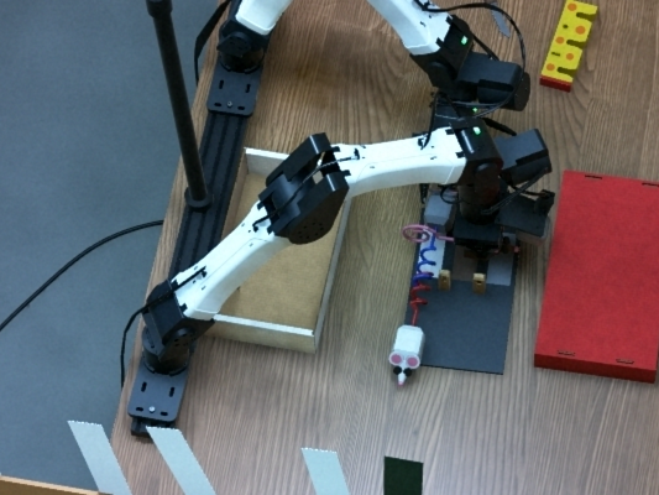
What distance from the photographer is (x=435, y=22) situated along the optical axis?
4164 millimetres

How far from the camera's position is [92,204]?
5.231m

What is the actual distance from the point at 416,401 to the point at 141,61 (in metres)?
1.354

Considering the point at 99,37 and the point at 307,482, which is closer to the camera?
the point at 307,482

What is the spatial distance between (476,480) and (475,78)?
1.842 ft

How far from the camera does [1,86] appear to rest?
5.352 m

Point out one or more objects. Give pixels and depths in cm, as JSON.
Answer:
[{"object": "cheese", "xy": [556, 58], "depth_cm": 444.2}, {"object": "white mouse", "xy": [403, 358], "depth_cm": 420.0}, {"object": "cardboard lid", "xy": [622, 238], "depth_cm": 427.1}]

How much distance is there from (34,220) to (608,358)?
1.388 metres

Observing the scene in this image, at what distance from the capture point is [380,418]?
4202 mm

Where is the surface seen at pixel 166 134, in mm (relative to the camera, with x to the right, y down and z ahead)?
(-287, -199, 5291)

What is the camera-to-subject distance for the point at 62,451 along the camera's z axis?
5012mm

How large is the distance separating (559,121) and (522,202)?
27.7cm

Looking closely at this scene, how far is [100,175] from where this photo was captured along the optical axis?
17.251 feet

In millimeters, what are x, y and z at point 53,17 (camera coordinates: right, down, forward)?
(-496, -412, 5415)

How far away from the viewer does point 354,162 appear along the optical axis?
155.37 inches

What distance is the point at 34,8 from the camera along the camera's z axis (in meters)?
5.427

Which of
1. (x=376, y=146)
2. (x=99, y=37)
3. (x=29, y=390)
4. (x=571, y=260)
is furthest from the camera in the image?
(x=99, y=37)

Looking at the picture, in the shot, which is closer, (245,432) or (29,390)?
(245,432)
